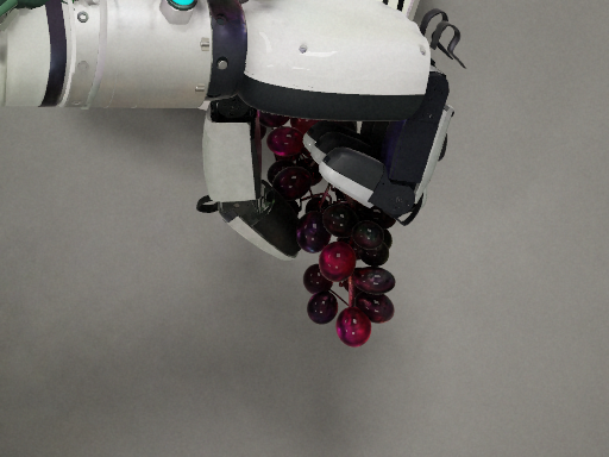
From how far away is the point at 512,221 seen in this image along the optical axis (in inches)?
32.51

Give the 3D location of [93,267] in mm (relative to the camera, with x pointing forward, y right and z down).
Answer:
(833, -140, 26)

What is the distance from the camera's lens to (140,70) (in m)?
0.549

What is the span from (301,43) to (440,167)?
12.00 inches

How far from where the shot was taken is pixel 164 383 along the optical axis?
79.8cm

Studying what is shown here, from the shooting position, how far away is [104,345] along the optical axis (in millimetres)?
811

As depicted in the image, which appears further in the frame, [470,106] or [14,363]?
[470,106]

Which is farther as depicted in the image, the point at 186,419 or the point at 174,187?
the point at 174,187

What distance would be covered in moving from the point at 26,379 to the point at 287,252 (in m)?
0.227

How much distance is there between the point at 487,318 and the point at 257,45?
308mm

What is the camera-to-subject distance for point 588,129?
84.9cm

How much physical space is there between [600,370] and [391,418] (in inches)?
5.25

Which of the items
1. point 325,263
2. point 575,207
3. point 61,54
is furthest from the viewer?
point 575,207

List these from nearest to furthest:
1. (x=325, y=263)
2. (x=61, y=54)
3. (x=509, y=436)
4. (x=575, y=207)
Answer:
(x=61, y=54) < (x=325, y=263) < (x=509, y=436) < (x=575, y=207)

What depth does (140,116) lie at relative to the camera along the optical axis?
2.875ft

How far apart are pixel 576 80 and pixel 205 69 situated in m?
0.385

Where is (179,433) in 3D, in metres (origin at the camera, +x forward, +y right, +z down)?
(0.784, -0.079, 0.128)

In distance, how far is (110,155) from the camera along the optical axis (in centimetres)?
86.6

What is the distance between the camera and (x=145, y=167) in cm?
86.0

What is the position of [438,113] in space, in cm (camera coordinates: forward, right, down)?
(58.8, 6.3, -5.4)

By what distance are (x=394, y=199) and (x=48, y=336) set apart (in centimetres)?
31.3

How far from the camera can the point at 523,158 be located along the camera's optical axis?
0.843 meters

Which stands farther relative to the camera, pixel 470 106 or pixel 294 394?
pixel 470 106
